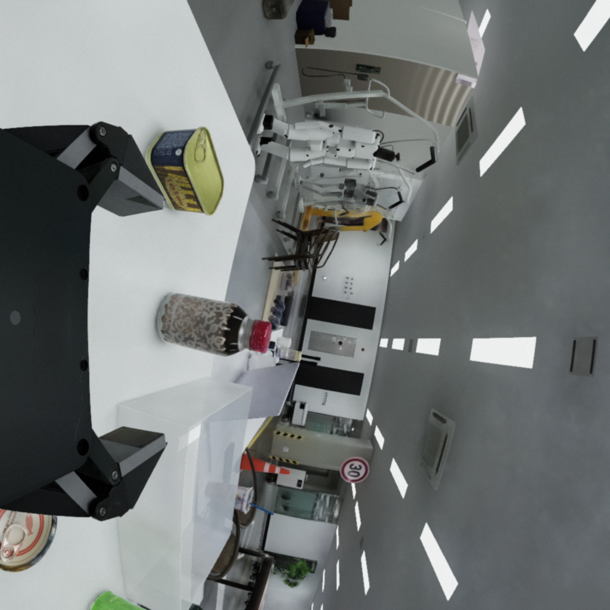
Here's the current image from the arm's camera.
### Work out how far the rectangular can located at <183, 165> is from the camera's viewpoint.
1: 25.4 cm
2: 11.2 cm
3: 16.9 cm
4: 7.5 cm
1: 25.4 cm

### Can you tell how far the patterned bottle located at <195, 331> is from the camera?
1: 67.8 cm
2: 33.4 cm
2: 33.4 cm

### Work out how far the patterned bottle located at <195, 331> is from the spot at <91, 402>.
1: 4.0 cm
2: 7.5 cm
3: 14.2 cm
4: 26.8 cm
3: 14.2 cm

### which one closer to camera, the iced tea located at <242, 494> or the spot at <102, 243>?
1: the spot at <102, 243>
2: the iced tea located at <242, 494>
1: the spot at <102, 243>

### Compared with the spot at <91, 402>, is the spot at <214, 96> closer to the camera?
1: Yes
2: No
2: No

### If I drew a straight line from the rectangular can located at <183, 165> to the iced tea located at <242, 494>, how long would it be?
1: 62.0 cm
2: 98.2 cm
2: 98.2 cm

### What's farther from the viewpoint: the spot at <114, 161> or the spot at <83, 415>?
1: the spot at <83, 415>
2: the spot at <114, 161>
2: the spot at <114, 161>

